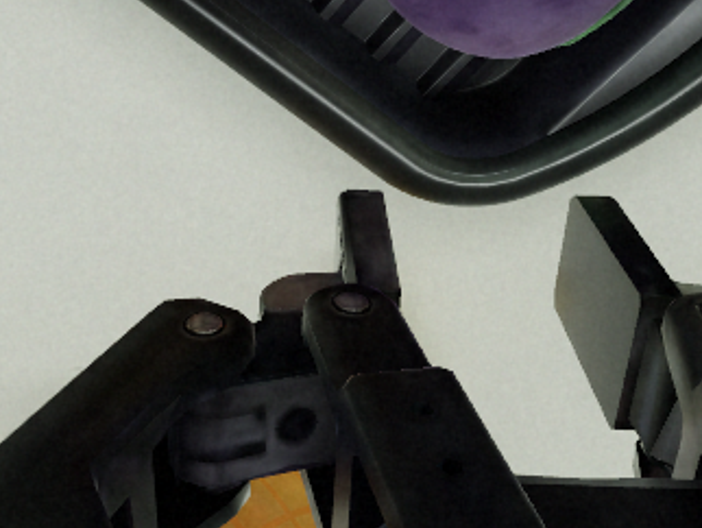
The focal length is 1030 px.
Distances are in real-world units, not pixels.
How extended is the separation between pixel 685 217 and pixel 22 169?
7.30 inches

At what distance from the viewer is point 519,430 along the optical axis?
0.343m

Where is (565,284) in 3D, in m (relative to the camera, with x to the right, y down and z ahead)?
(0.035, 0.003, 0.175)

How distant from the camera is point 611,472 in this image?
1.163 ft

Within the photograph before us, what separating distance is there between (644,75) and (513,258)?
0.246ft

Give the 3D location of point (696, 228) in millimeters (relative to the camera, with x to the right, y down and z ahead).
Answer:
(96, -10, 301)

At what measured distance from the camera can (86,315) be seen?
0.311 m

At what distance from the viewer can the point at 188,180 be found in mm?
285

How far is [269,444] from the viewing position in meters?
0.128

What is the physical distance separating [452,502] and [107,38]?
0.659 ft

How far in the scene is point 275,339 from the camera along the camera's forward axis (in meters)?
0.132

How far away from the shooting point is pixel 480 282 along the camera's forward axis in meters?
0.309

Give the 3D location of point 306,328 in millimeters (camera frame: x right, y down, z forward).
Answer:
(-6, 8, 129)

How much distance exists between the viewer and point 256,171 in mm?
285

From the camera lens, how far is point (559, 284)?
17.9 cm
